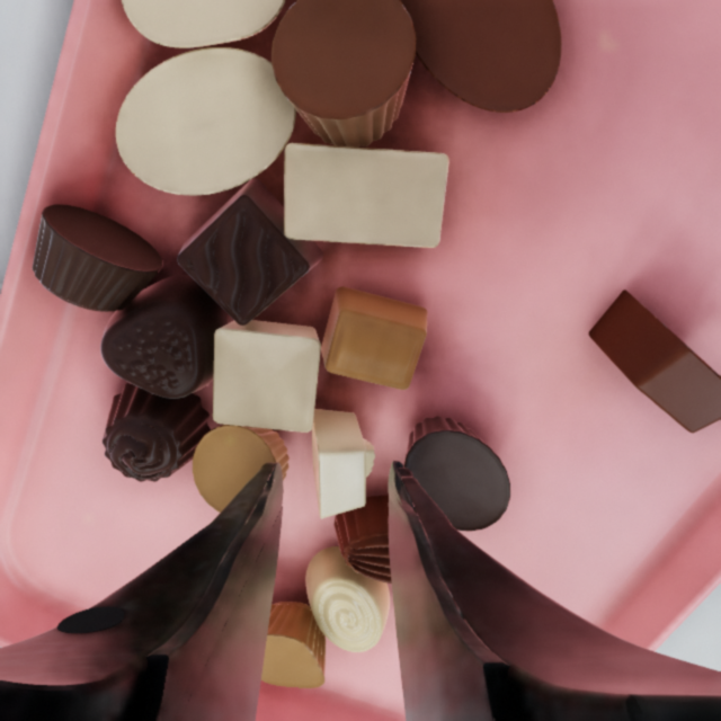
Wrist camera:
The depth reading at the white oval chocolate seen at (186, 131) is 12.2 centimetres.
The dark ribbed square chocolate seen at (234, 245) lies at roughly 12.8 centimetres from the camera.
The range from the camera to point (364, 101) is 10.6 centimetres.
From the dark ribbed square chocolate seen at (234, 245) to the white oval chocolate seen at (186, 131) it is 2.6 centimetres.
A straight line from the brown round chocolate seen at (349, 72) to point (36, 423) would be 13.2 centimetres long.
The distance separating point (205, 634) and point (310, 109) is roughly 9.2 centimetres.
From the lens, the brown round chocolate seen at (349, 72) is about 10.8 centimetres away.
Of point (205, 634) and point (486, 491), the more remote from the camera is point (486, 491).
